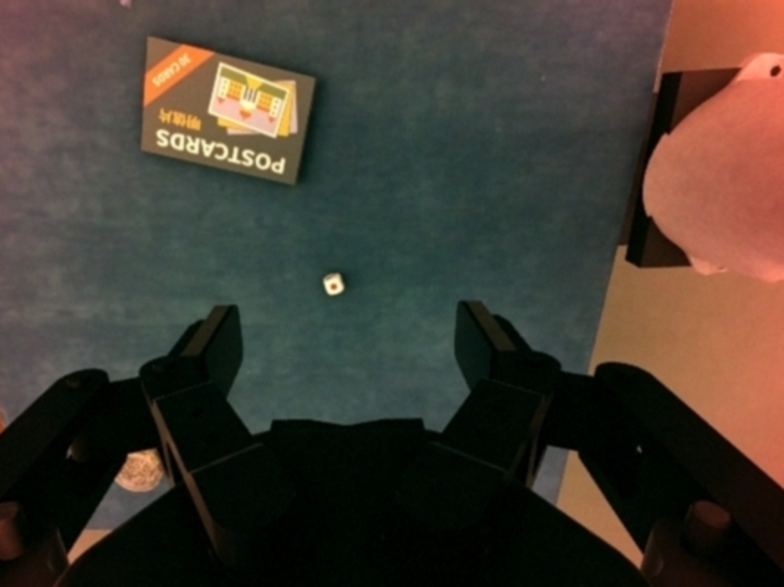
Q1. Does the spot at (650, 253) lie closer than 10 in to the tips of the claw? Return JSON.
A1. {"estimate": false}

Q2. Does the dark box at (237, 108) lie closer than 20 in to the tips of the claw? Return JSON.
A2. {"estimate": true}

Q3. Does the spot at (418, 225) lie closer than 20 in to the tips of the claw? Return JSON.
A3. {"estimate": true}

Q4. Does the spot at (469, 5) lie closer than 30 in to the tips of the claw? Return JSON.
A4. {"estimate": true}

